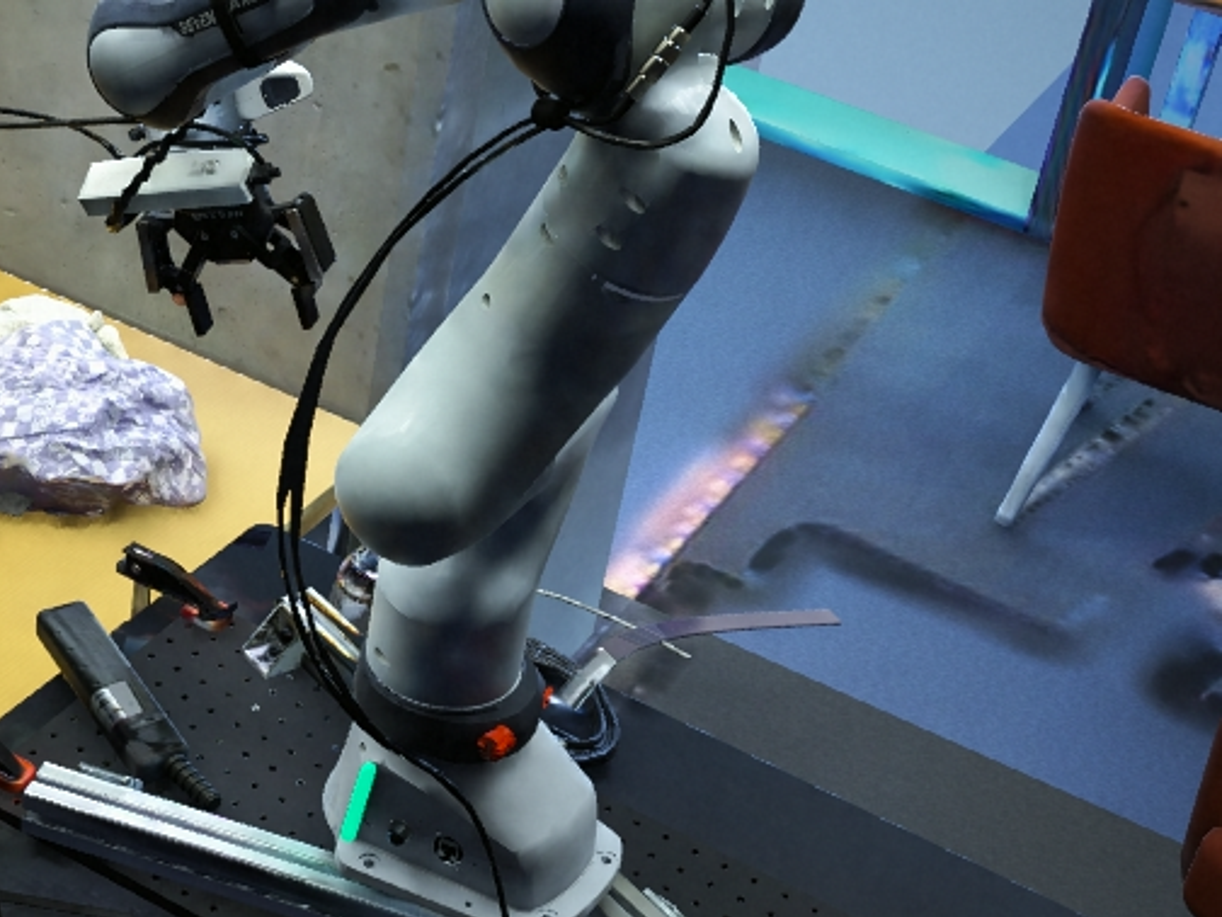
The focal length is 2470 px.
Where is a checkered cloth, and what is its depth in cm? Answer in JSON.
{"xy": [124, 416], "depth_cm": 229.5}
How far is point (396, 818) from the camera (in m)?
1.736
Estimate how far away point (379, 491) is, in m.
1.526
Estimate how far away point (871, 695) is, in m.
3.471
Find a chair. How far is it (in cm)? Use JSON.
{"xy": [1157, 265], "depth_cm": 346.7}
